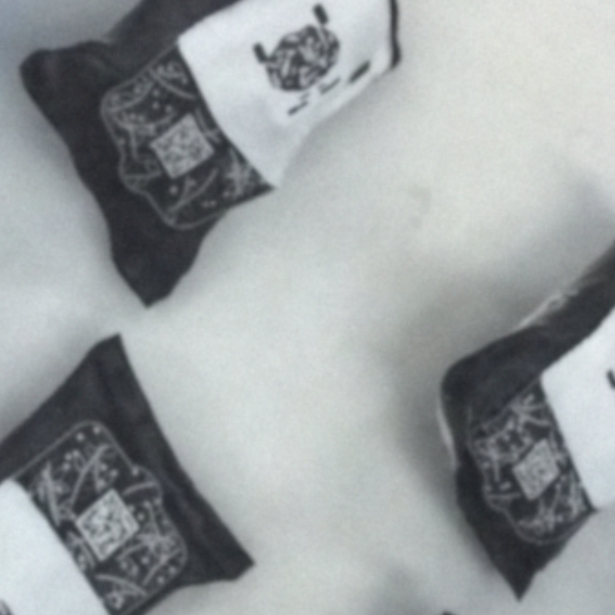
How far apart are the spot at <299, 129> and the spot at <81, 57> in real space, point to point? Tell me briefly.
Straight line: 7.7 cm.
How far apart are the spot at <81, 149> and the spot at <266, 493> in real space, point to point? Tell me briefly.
Straight line: 12.4 cm.
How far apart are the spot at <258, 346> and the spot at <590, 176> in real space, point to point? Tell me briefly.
Straight line: 14.1 cm.
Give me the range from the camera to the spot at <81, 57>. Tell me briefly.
I'd say 26.0 cm.
